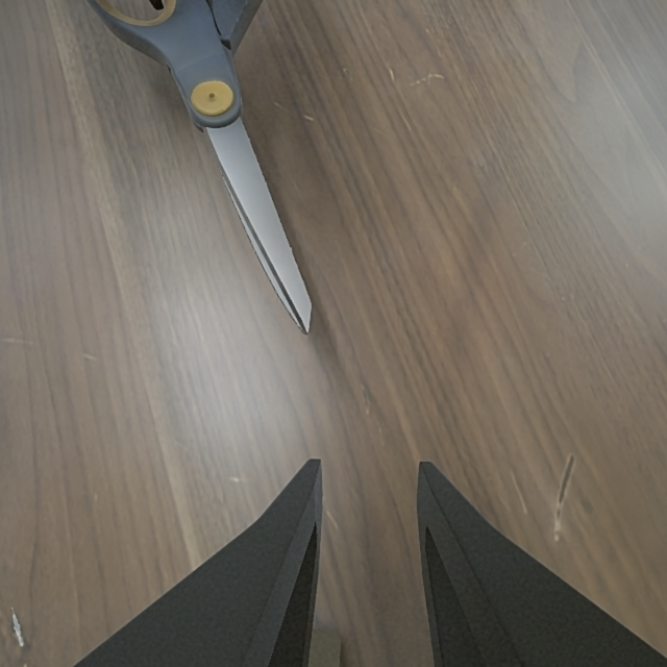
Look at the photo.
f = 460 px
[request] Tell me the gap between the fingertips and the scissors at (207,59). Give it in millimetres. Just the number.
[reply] 162
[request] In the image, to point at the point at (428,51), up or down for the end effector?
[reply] up
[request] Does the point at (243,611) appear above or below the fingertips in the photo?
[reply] Below.
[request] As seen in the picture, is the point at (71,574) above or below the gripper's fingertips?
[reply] Below.
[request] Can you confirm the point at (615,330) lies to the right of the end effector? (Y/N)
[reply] Y.
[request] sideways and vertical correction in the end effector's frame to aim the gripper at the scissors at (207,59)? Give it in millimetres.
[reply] left 63 and up 102
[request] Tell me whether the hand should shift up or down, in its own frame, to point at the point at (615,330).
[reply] down
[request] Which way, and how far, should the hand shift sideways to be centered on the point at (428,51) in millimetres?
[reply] right 33
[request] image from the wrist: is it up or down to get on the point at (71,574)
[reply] down
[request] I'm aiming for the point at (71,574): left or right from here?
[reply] left
